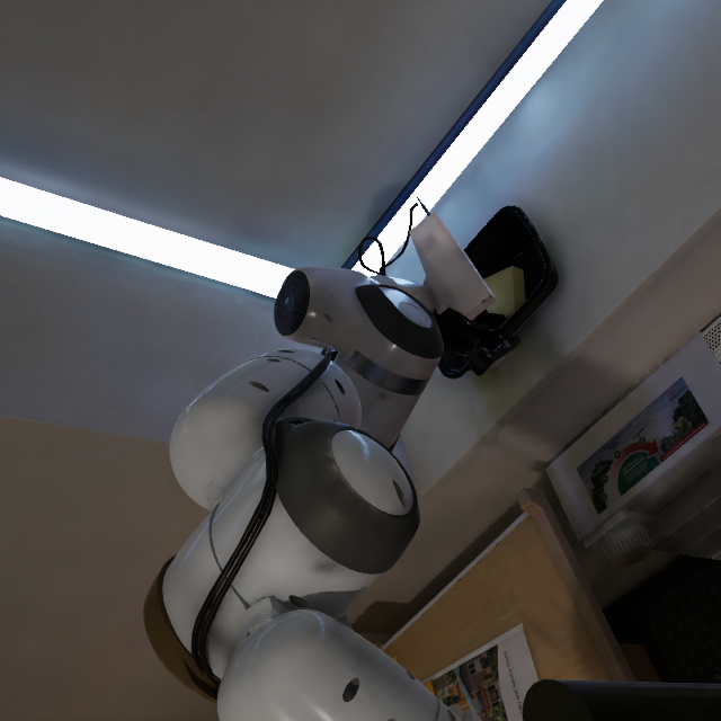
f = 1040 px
What's the depth of the thermostat knob at 637,543 in this frame?
A. 136cm B. 289cm
Answer:
A
How far apart are the surface at 461,198 and the thermostat knob at 637,543 in real space, point to point?
A. 53cm B. 27cm
Answer:
A
How far back from the lens is the wooden furniture at 567,615?
A. 128cm B. 63cm C. 31cm
Answer:
A
In the actual world, the surface at 490,584 is how far from the wooden furniture at 567,615?
A. 14cm B. 10cm
Answer:
A
Length of the straight line joining the surface at 44,317 and the surface at 674,293?
A. 139cm B. 76cm C. 41cm
Answer:
B
Distance, the surface at 470,495 to the surface at 153,322?
A. 109cm B. 231cm C. 51cm
Answer:
C
Estimate depth: the surface at 490,584.
A. 66cm B. 296cm C. 628cm D. 140cm
Answer:
D
